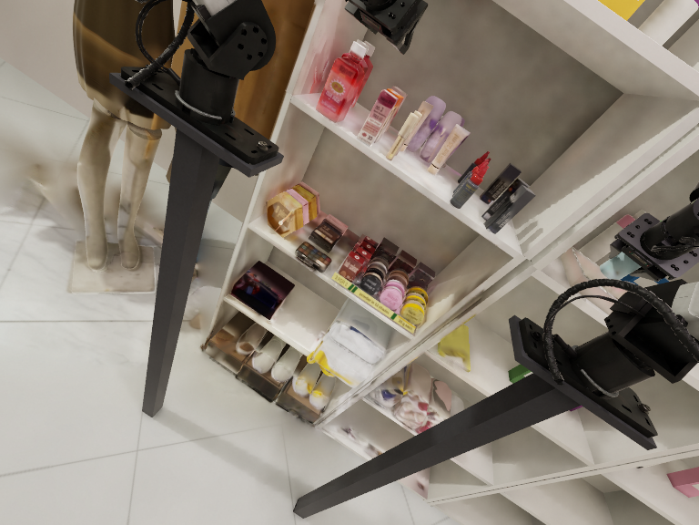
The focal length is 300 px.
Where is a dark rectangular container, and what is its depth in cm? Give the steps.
Location: (269, 293)
Edges: (242, 275), (283, 303)
Size in the image = sqrt((283 - 242)^2 + (303 - 275)^2) = 50 px
Actual size ≈ 17.6 cm
Distance from the camera = focal length * actual size / size in the image = 300 * 17.6 / 50 = 105.6 cm
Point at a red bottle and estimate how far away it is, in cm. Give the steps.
Location: (348, 68)
Edges: (326, 81), (355, 94)
Size in the image = sqrt((355 - 326)^2 + (94 - 81)^2) = 32 px
Actual size ≈ 6.8 cm
Distance from the camera = focal length * actual size / size in the image = 300 * 6.8 / 32 = 63.8 cm
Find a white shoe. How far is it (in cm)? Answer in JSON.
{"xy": [317, 394], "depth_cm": 120.5}
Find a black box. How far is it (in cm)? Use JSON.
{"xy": [501, 214], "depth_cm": 63.2}
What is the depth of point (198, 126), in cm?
36.9
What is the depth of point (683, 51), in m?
0.58
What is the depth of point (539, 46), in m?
0.70
